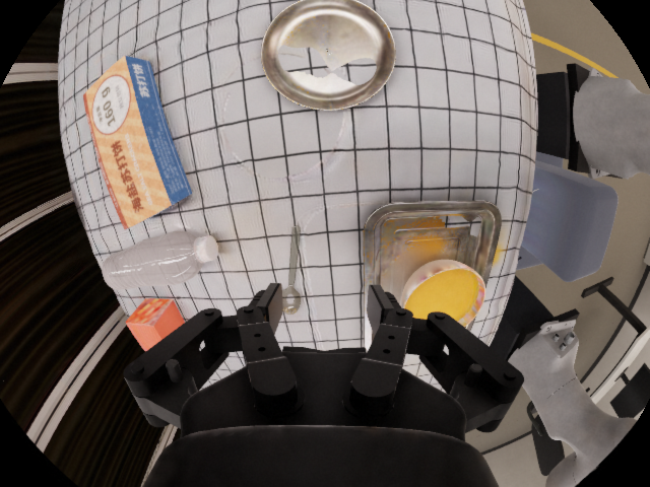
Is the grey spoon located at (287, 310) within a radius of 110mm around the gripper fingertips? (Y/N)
N

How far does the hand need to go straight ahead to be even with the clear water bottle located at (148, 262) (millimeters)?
104

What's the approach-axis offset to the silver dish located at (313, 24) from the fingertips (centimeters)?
9.2

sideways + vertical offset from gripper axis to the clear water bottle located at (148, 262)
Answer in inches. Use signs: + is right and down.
(-8.8, 0.4)

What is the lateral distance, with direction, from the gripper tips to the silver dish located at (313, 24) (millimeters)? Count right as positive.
-13

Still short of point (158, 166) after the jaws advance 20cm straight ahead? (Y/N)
N

